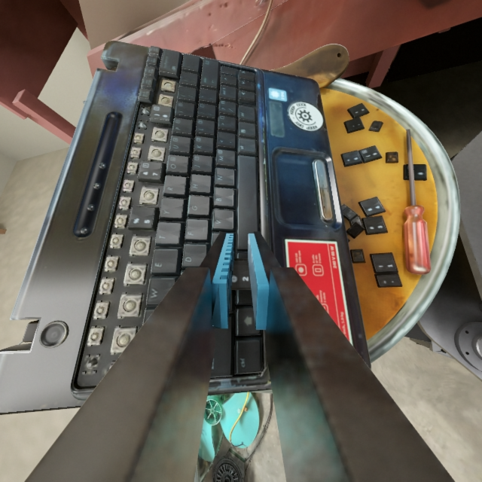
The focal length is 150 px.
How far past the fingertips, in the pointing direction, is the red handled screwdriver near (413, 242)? 38 millimetres
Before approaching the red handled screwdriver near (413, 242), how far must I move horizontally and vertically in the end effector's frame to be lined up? right: 145 millimetres / down: 12 millimetres
